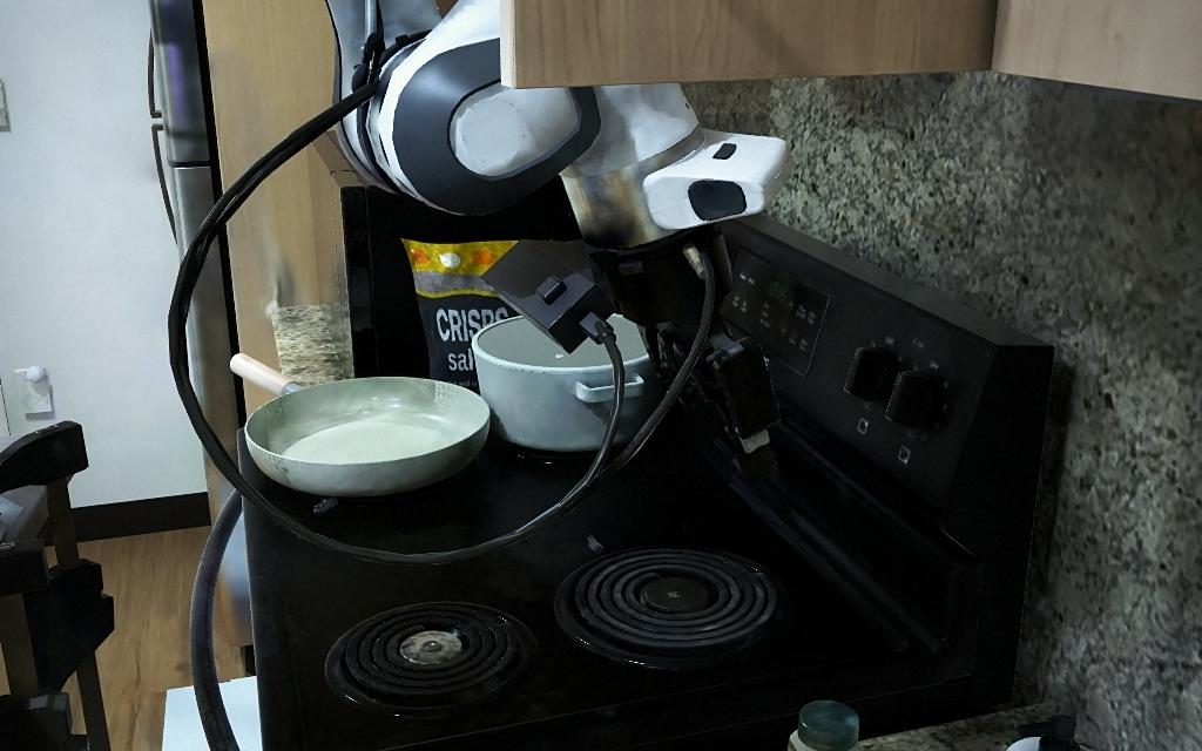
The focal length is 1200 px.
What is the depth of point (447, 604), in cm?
113.5
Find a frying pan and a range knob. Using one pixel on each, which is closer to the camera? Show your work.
Frying pan: pixel (367, 414), depth ≈ 155.9 cm
Range knob: pixel (920, 393), depth ≈ 102.2 cm
Comparison: 102.2 < 155.9
Answer: range knob
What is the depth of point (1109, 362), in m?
0.961
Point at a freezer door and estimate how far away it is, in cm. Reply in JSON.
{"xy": [186, 139], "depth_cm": 224.0}
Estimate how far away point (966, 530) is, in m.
1.009
